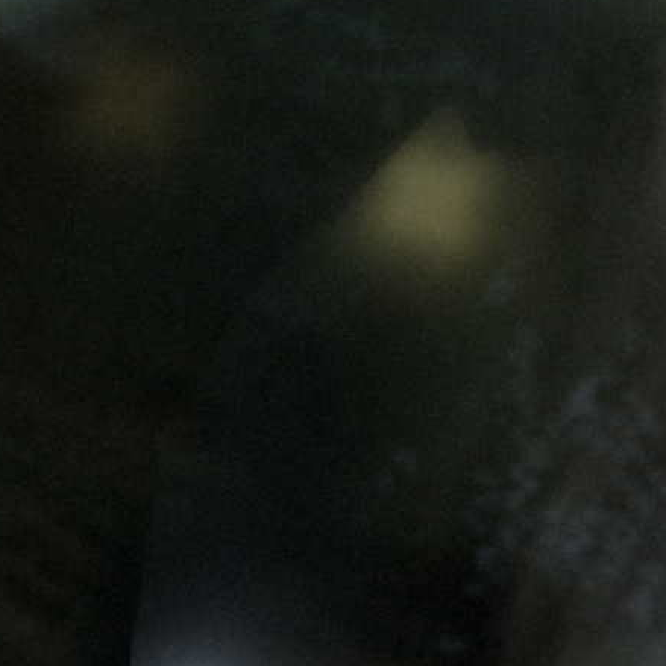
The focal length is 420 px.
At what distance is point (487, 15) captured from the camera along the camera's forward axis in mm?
53

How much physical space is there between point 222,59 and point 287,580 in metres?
0.07

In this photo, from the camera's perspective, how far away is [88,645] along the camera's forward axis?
1.92 inches

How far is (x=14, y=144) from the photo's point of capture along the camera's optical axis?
50 mm

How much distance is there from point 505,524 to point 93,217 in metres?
0.07

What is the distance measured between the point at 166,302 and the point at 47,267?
0.066 ft

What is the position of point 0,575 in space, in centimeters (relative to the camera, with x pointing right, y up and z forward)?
(-6.0, -3.9, 4.8)

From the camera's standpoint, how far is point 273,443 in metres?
0.05

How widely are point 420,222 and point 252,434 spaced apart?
1.35 inches

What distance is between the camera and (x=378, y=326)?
0.169 feet

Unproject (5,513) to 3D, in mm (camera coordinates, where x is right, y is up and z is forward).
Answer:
(-54, -26, 49)

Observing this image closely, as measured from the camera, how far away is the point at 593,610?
0.05 metres

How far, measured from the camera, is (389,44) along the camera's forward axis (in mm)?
52

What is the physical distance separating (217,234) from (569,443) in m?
0.06

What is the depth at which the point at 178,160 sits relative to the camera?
5.1cm

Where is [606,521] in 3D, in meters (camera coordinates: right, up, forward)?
(0.045, -0.027, 0.053)

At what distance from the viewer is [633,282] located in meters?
0.05
